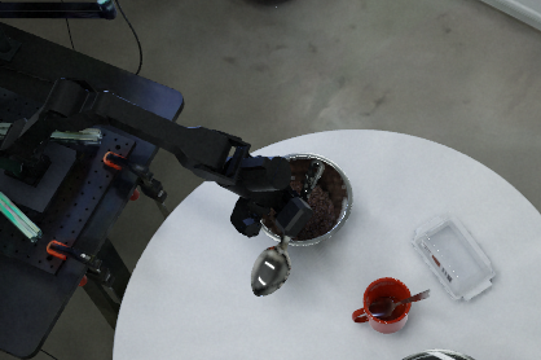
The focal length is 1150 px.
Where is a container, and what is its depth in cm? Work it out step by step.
Location: (445, 245)
Edge pixels: (429, 221), (476, 285)
Apparent span = sqrt((476 - 429)^2 + (285 - 221)^2) = 79 px
Real span ≈ 15.6 cm
Distance from the camera = focal length * real span / apparent span = 1150 * 15.6 / 79 = 227.1 cm
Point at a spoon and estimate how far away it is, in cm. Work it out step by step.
Location: (276, 270)
Edge pixels: (260, 254), (285, 279)
Apparent span = sqrt((285 - 260)^2 + (279 - 254)^2) = 35 px
Real span ≈ 6.8 cm
Distance from the camera = focal length * real span / apparent span = 1150 * 6.8 / 35 = 223.4 cm
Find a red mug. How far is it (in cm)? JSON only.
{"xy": [397, 323], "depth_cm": 216.1}
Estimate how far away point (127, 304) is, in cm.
222.2
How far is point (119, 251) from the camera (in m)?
3.052
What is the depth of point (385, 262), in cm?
227.4
